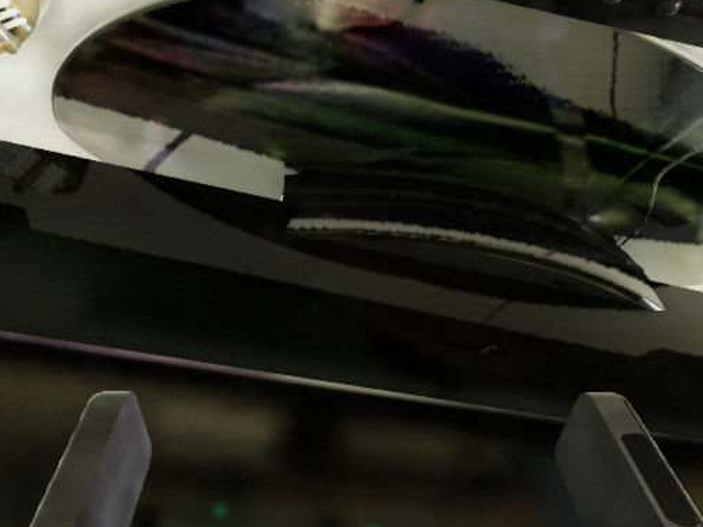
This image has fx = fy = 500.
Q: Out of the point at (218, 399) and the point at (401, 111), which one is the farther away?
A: the point at (401, 111)
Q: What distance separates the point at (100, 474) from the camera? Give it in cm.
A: 7.8 cm
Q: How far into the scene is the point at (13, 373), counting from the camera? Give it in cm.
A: 15.9 cm
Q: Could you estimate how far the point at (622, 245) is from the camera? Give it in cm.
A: 29.5 cm
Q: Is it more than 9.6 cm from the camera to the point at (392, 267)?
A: yes
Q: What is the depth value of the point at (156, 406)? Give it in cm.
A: 16.7 cm
